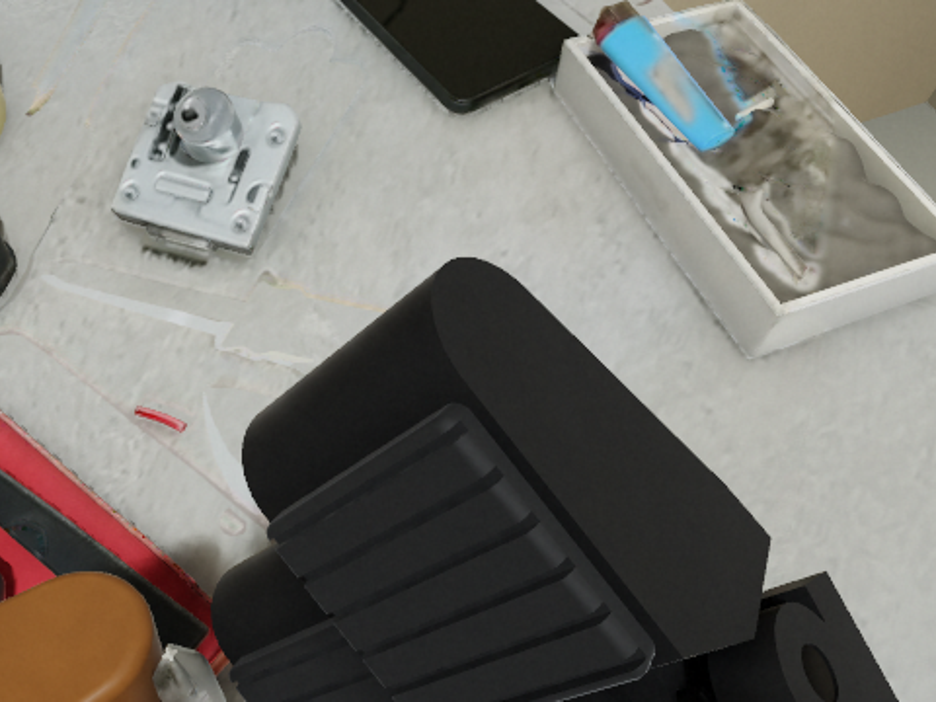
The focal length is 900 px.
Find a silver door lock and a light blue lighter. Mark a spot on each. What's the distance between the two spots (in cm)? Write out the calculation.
Silver door lock: pixel (188, 156), depth ≈ 37.5 cm
Light blue lighter: pixel (626, 38), depth ≈ 39.5 cm
Difference in the image plane ≈ 19.7 cm
Depth difference = 39.5 - 37.5 = 2.0 cm
Straight-line distance = √(difference in the image plane² + depth difference²) = √(19.7² + 2.0²) = 19.8 cm
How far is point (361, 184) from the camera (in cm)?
39.7
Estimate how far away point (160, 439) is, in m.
0.326
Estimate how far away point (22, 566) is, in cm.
29.7
